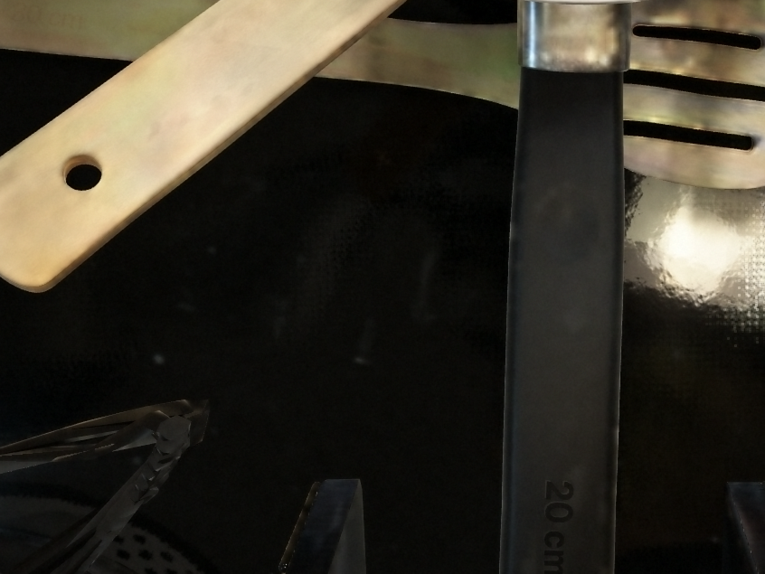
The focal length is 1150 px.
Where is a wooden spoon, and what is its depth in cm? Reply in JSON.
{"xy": [116, 122], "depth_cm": 22.8}
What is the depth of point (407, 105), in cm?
35.8
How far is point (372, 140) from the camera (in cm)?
36.0
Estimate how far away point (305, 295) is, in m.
0.37
